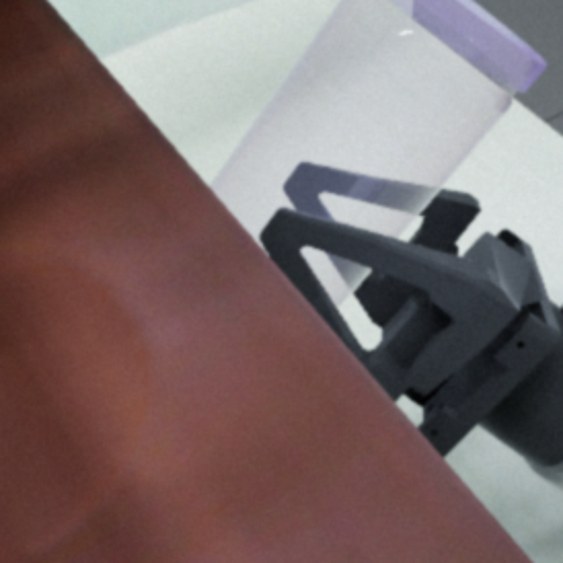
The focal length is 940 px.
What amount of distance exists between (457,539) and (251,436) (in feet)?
0.186

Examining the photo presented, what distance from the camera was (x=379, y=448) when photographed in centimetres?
24.1

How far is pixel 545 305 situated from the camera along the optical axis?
34.7 cm

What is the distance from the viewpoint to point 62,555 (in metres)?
0.223

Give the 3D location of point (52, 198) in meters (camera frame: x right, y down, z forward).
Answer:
(-0.074, -0.027, 0.299)

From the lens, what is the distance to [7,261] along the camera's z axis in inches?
11.12

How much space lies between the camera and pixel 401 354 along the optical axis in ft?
1.109

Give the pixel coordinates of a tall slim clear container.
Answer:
(338, 136)

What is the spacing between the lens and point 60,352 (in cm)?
26.1

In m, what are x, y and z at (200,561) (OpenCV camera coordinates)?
(-0.020, 0.067, 0.222)

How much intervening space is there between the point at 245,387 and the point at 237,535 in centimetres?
4.3

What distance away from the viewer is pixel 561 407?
359 millimetres

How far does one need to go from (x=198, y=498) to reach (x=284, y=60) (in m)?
0.596

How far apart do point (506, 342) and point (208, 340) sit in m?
0.116

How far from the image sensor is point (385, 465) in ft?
0.782
